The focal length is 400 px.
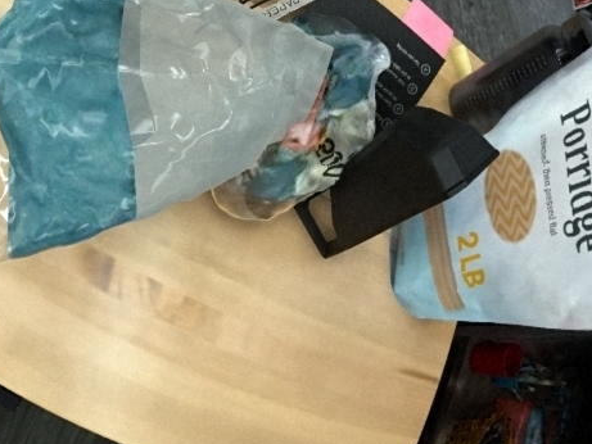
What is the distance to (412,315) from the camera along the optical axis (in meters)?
0.39

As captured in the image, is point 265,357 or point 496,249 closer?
point 496,249

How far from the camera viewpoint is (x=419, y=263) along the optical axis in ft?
1.17

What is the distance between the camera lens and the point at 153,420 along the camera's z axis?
272mm

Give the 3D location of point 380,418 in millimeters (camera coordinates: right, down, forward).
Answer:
(85, 192, 357)

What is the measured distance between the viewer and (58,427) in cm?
102.3

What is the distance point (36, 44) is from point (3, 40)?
0.057 ft

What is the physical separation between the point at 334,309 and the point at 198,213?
0.15 meters

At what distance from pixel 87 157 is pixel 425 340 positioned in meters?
0.36

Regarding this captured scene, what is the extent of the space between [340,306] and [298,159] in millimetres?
163

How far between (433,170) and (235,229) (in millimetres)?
172

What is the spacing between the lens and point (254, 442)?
0.994 ft

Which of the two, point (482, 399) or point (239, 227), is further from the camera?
point (482, 399)

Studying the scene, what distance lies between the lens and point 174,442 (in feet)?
0.90

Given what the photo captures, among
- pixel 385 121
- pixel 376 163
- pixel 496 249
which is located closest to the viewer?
pixel 376 163

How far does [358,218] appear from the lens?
291mm

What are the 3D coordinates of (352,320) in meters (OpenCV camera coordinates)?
(0.052, 0.090, 0.360)

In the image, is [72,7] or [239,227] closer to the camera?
[72,7]

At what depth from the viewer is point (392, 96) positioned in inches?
15.07

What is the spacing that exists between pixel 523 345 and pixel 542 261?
2.298 ft

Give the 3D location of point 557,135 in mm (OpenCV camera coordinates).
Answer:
(199, -58, 255)

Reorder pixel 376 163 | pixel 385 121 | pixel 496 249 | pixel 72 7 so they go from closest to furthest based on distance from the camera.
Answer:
pixel 72 7
pixel 376 163
pixel 496 249
pixel 385 121

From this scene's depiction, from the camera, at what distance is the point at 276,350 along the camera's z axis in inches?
12.77
